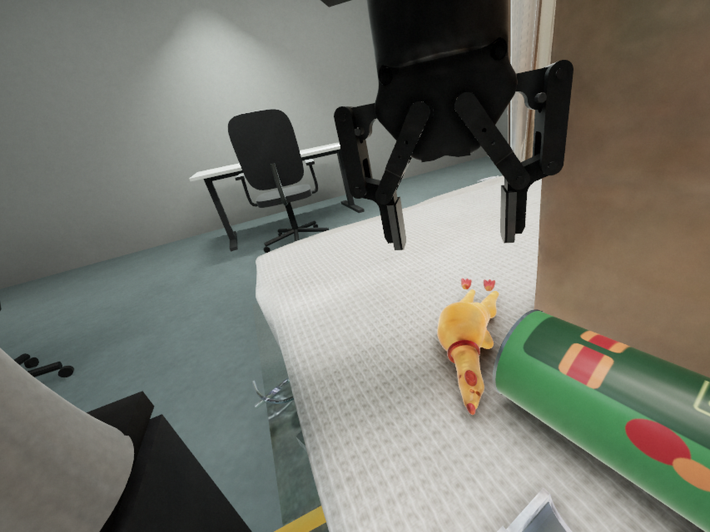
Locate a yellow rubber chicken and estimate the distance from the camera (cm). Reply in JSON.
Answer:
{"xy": [460, 332], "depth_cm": 24.0}

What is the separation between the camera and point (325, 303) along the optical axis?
0.39 metres

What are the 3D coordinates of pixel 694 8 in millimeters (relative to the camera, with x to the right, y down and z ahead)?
(165, -125, 127)

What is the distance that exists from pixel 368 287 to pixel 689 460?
0.32 meters

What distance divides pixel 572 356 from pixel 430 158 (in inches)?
5.73

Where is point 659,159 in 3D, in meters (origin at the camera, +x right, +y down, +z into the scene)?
(0.180, -0.063, 0.156)

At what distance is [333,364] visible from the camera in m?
0.28

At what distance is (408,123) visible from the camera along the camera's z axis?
0.569 feet

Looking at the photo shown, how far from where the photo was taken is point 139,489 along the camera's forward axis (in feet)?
0.73

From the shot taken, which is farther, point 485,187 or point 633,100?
point 485,187

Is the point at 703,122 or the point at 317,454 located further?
the point at 317,454

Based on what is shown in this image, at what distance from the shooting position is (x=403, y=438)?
0.668 feet

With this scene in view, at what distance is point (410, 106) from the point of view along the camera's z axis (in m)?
0.17

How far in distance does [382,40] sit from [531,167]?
0.374 ft

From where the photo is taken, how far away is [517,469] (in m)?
0.17

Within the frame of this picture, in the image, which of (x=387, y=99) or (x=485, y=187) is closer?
(x=387, y=99)

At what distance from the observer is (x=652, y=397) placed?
126 mm

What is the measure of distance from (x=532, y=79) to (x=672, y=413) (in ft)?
0.59
